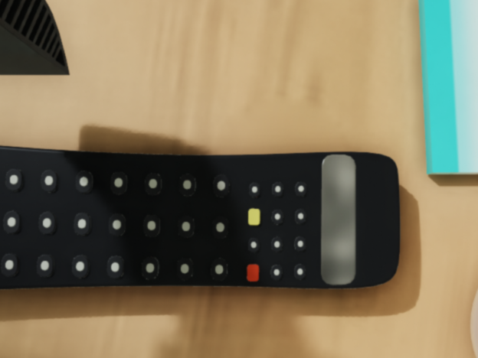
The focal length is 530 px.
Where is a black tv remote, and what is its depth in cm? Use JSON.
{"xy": [135, 204], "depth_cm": 17.3}
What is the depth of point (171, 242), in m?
0.172
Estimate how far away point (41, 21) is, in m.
0.146
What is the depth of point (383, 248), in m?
0.176
